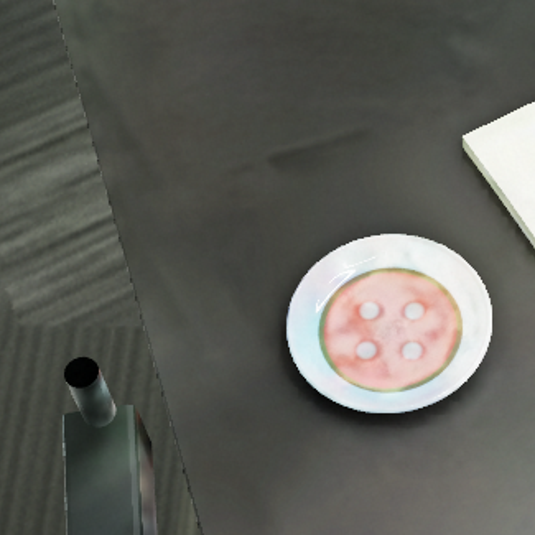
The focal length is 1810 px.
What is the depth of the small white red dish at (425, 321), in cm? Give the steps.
Physical span ~ 8.8 cm
Edge pixels: (286, 323), (491, 323)
Span in pixels = 491 - 286 = 205 px
Depth = focal length * physical span / span in pixels = 1810 * 8.8 / 205 = 77.7 cm
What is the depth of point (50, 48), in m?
1.96
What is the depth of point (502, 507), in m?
0.73
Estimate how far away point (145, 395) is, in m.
1.72
